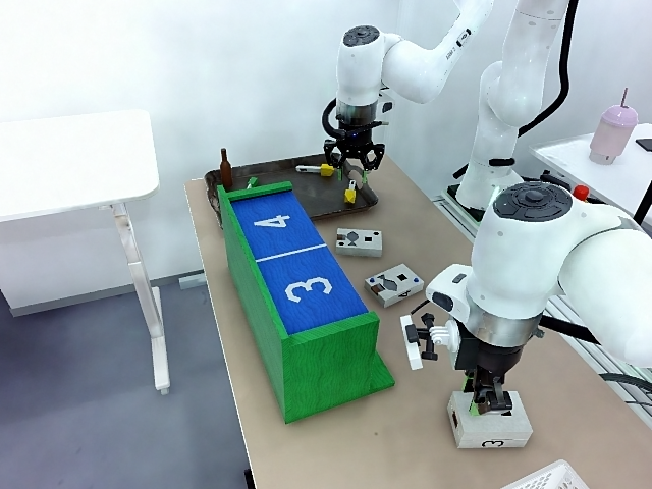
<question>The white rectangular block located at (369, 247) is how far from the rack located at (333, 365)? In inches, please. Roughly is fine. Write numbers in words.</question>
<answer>Sixteen inches.</answer>
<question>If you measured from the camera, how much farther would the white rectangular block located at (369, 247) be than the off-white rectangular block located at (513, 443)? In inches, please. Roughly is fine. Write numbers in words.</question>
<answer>Thirteen inches.</answer>
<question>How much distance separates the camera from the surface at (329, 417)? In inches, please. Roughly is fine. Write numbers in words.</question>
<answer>Twenty-eight inches.</answer>
